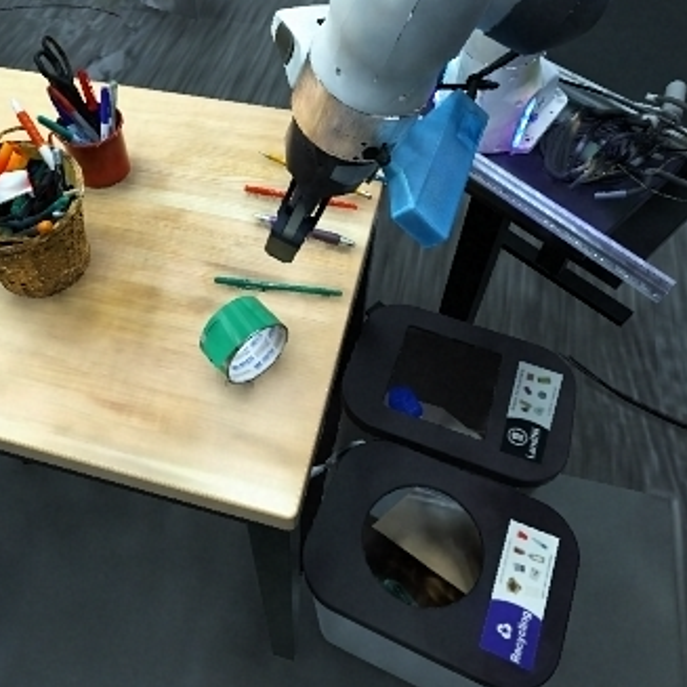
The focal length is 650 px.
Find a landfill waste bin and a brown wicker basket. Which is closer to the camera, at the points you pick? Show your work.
Landfill waste bin: pixel (511, 389), depth: about 119.8 cm
Brown wicker basket: pixel (51, 267), depth: about 74.6 cm
Comparison: 74.6 < 119.8
Closer to the camera: brown wicker basket
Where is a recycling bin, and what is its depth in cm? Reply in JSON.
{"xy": [536, 585], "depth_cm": 99.1}
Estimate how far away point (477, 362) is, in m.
1.346
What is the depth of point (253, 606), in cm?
150.2
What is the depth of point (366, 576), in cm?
100.9
